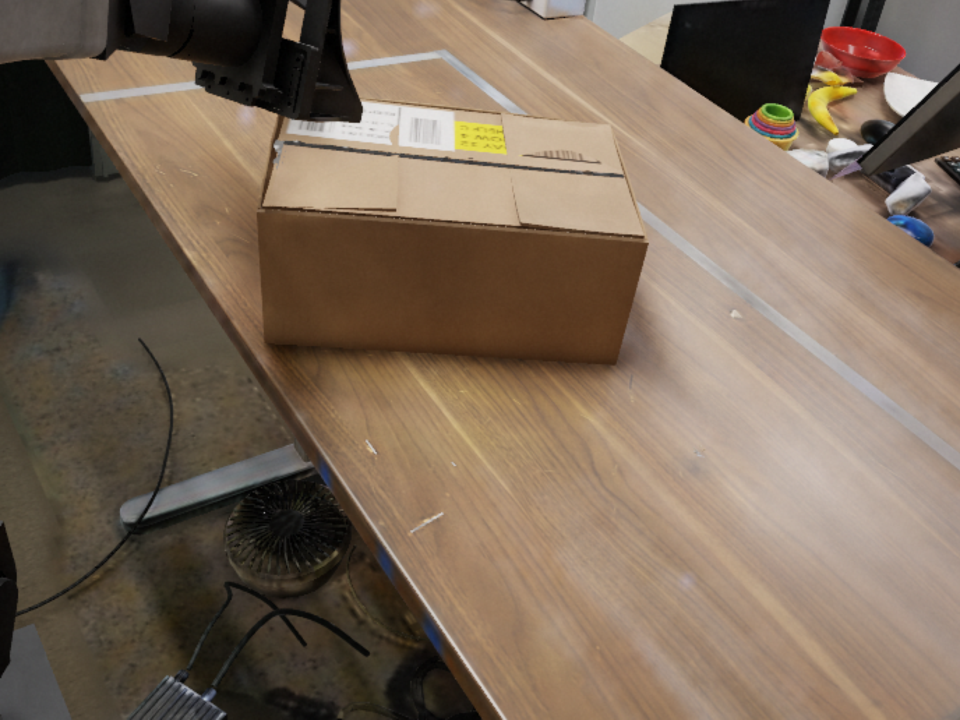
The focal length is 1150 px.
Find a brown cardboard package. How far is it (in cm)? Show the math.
Position in the image: (479, 260)
Edge pixels: (256, 216), (648, 241)
Size in the image = √((648 − 256)² + (241 − 216)²) = 393 px
Actual size ≈ 31.4 cm
Depth = focal length × actual size ÷ size in the image = 1150 × 31.4 ÷ 393 = 91.9 cm
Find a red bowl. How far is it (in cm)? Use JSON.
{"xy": [867, 60], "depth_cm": 204.0}
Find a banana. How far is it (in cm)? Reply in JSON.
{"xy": [821, 103], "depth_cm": 192.1}
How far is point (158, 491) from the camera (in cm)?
194.8
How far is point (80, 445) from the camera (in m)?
2.087
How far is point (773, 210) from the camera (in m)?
1.293
